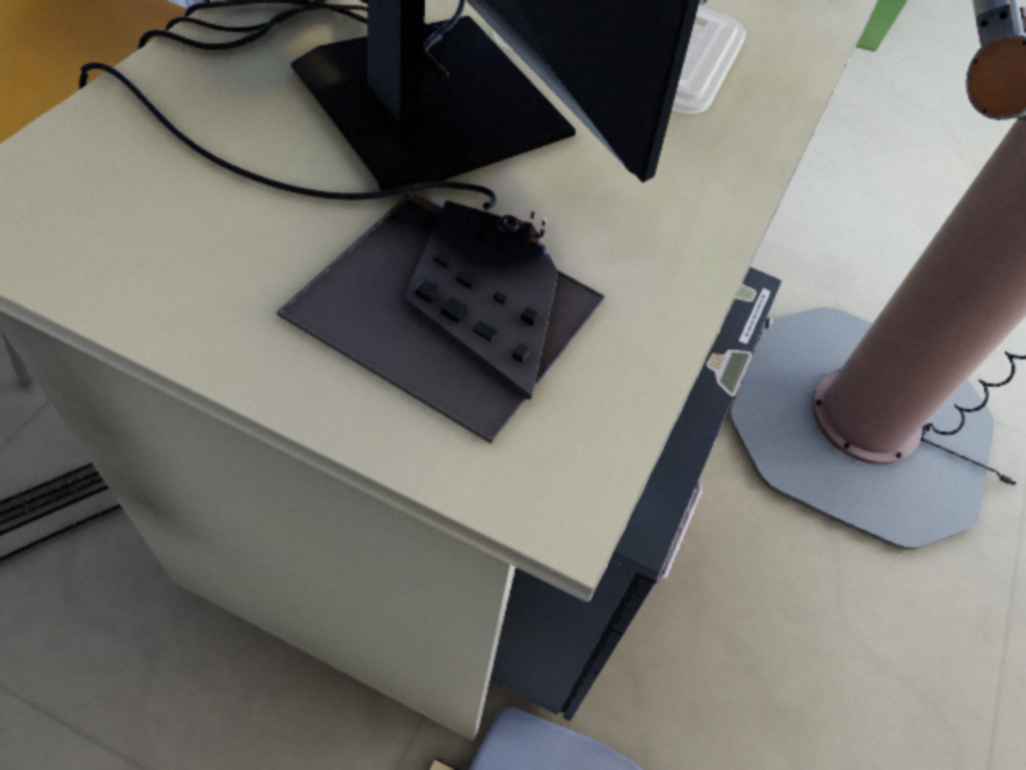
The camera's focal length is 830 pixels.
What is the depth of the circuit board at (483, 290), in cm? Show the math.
Physical span ≈ 11.4 cm
Endpoints: (418, 262), (548, 318)
Span in pixels = sqrt((548 - 418)^2 + (318 - 262)^2) = 142 px
Distance from the camera = focal length * physical span / span in pixels = 830 * 11.4 / 142 = 66.6 cm
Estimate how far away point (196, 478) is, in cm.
82.6
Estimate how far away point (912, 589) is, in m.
1.417
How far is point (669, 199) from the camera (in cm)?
76.7
